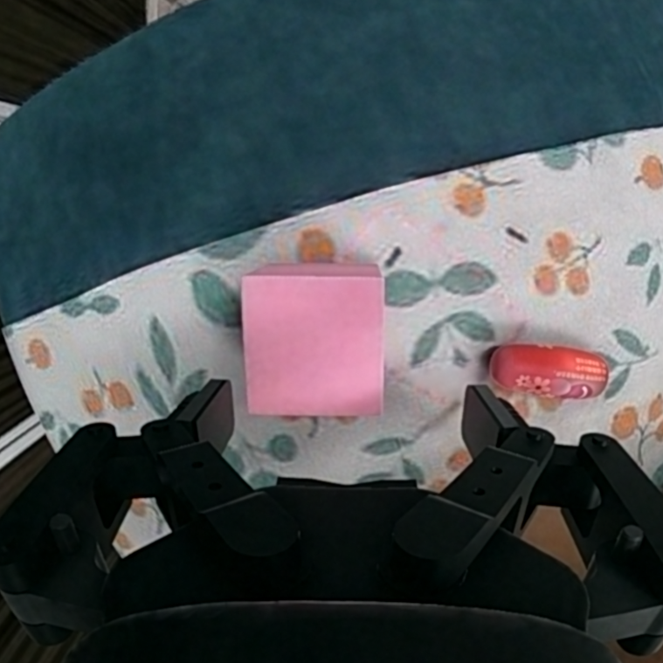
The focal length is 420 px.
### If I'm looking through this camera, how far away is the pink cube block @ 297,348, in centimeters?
19.9 cm

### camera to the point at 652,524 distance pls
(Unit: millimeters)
60 mm

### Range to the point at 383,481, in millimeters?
89 mm

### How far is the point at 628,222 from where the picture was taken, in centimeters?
22.6 cm

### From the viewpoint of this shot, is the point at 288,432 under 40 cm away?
yes

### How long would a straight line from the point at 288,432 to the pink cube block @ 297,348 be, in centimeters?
10.3 cm

